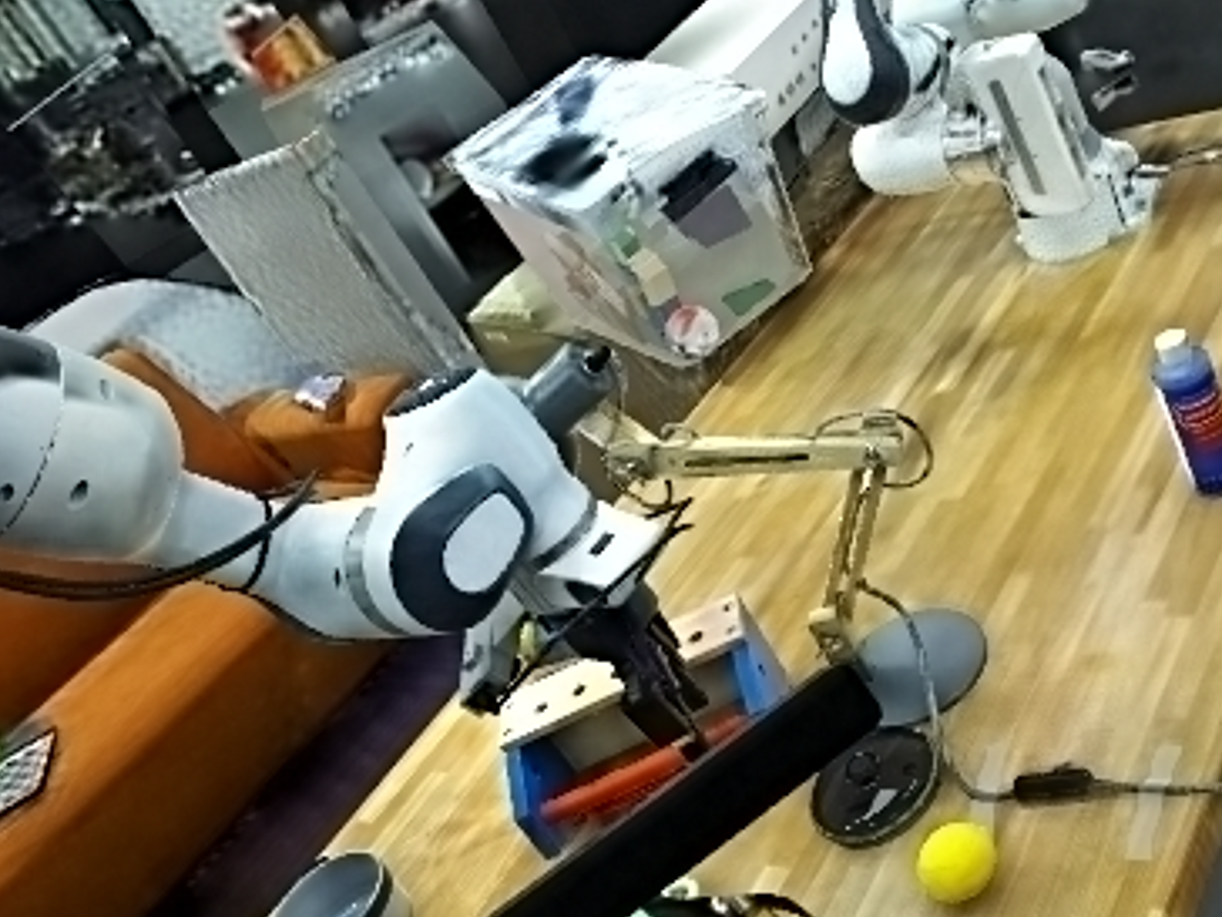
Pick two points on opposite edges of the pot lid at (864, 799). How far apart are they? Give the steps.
Actual size ≈ 11.9 cm
Edges: (821, 832), (936, 744)
Size in the image = sqrt((936 - 821)^2 + (832 - 744)^2) = 145 px
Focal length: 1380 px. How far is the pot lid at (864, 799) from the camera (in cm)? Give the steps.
Depth = focal length * actual size / size in the image = 1380 * 11.9 / 145 = 113.3 cm
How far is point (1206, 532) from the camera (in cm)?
123.7
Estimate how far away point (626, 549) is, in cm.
93.7
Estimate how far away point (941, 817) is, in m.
1.111
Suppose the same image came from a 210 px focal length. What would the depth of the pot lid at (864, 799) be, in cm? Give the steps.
Depth = focal length * actual size / size in the image = 210 * 11.9 / 145 = 17.2 cm
